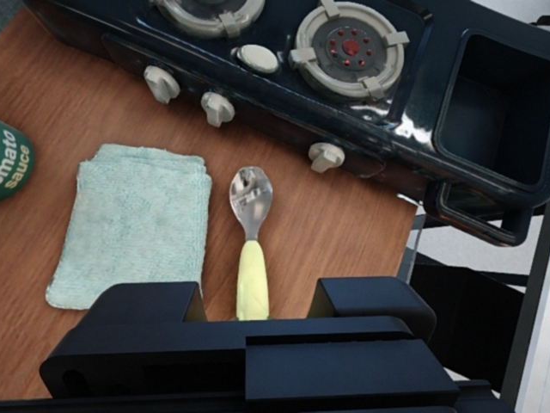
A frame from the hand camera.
- For this image, determine the depth of the spoon at 248,209.
- around 16.8 centimeters
- Distance, the point at 259,57 to the light teal cloth at 147,198?
- around 12.8 centimeters
- Estimate the distance that separates the spoon at 248,209 and the point at 511,159.
- around 20.9 centimeters
- How far back from the lens is the light teal cloth at 147,198?
- around 16.2 centimeters
- closest to cam between the point at 19,9 and the point at 259,57?
- the point at 259,57
- distance from camera to the point at 485,23?
- around 19.5 centimeters
- Determine the distance from the point at 185,56 to the point at 153,188.
- around 9.6 centimeters
- Is the distance from the camera to the point at 153,188 smaller than the distance from the camera to the point at 549,87? Reply YES or NO.
- YES
